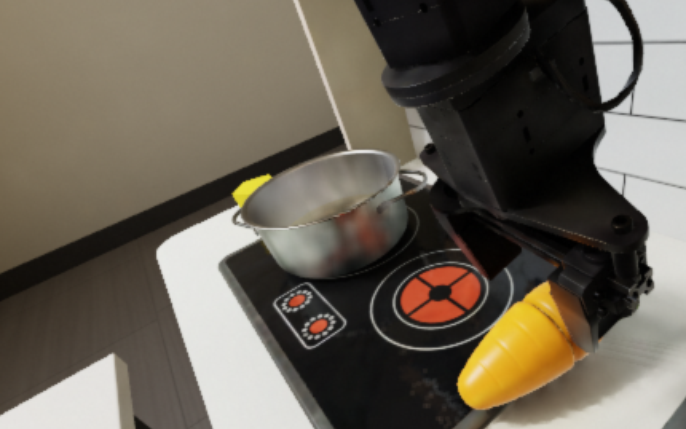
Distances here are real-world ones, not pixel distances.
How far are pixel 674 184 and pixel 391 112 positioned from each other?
0.272 m

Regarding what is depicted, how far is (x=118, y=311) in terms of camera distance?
5.209ft

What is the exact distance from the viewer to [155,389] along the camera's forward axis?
1.137 m

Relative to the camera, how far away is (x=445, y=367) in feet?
0.597

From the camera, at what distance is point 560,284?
0.326 feet

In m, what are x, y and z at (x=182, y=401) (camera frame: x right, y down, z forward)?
(-0.374, 0.484, 1.058)

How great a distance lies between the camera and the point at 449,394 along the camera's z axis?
168 millimetres

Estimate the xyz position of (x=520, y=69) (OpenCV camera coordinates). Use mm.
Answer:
(46, -35, 95)

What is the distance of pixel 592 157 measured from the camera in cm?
10.5

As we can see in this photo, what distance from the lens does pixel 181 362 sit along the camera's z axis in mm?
1198

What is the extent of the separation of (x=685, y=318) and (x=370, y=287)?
0.600 ft

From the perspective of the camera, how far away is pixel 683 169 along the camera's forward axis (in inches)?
7.12

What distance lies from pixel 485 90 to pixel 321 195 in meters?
0.280
